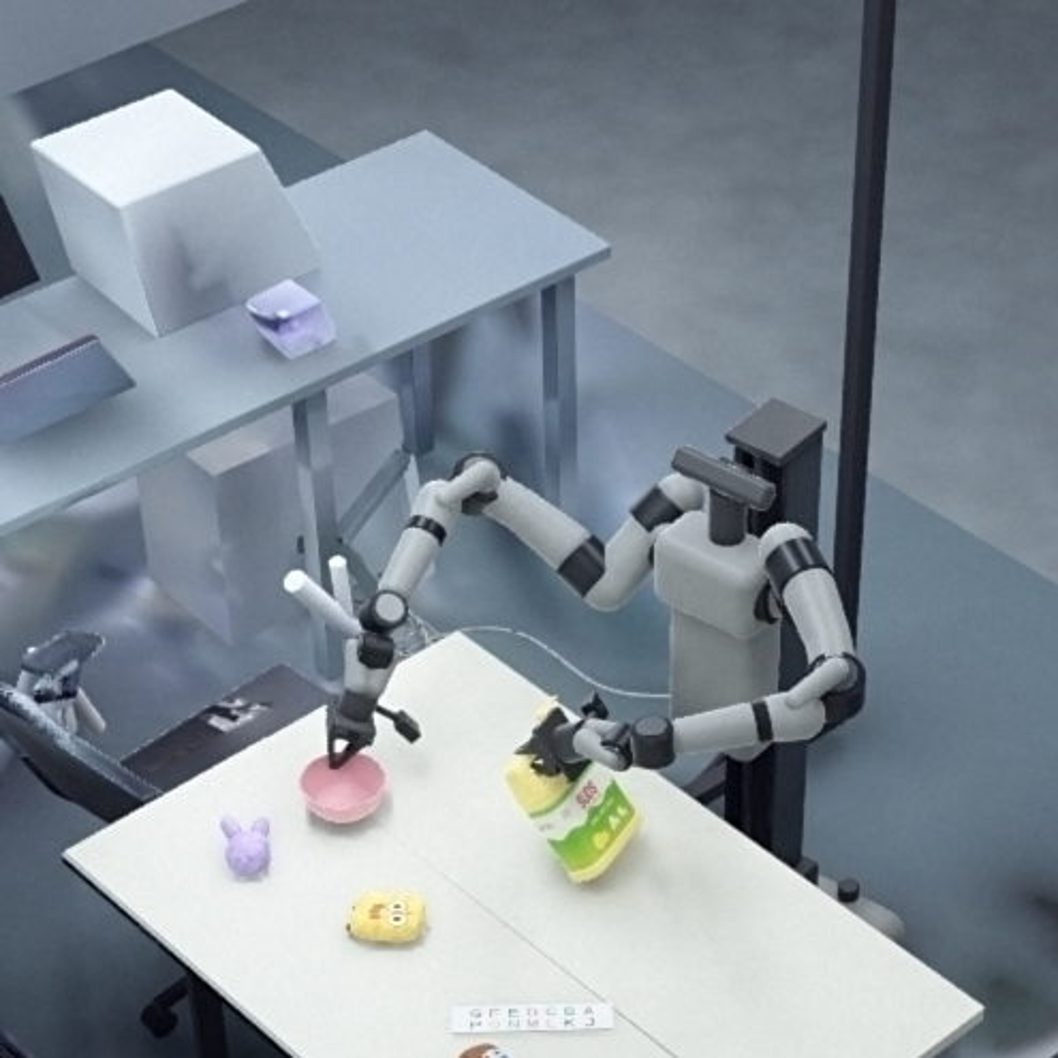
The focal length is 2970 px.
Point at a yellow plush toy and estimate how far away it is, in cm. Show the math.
Position in the image: (375, 918)
Edge pixels: (350, 918), (425, 918)
Size in pixels = 425 - 350 = 75 px
True size ≈ 11.0 cm
Depth = focal length × true size / size in pixels = 2970 × 11.0 / 75 = 435.6 cm
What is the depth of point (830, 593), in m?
4.42
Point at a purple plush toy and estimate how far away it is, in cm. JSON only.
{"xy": [246, 845], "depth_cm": 449.1}
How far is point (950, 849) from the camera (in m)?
5.66
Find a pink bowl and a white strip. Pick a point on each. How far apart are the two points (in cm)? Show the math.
Pink bowl: pixel (317, 781), depth ≈ 464.0 cm
White strip: pixel (518, 1020), depth ≈ 428.0 cm
Gap across the image ≈ 47.2 cm
Depth gap = 464.0 - 428.0 = 36.0 cm
Straight-line distance = √(gap across the image² + depth gap²) = √(47.2² + 36.0²) = 59.4 cm
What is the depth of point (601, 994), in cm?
432.6
